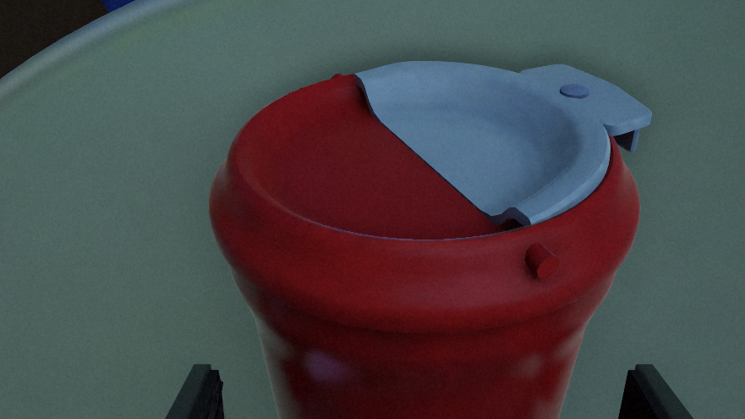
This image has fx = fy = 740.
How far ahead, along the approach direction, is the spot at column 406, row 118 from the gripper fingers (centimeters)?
Ignoring sideways offset, the spot at column 406, row 118 is ahead of the fingertips along the gripper's pointing direction by 2.2 cm.

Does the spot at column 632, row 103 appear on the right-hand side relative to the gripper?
Yes.

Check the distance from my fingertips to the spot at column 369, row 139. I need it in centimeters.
Measured from the fingertips, the spot at column 369, row 139 is 6.4 cm away.

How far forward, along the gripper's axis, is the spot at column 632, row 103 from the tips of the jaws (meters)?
The forward offset of the spot at column 632, row 103 from the gripper's fingertips along the approach axis is 0.009 m.

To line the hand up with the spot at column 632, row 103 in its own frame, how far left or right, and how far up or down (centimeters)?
The in-plane displacement from the gripper axis to the spot at column 632, row 103 amounts to 4.3 cm to the right and 7.0 cm up.

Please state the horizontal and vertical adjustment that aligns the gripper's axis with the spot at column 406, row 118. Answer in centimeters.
Aligning the claw with the spot at column 406, row 118 in the gripper's own frame takes 0.4 cm to the left and 6.4 cm up.

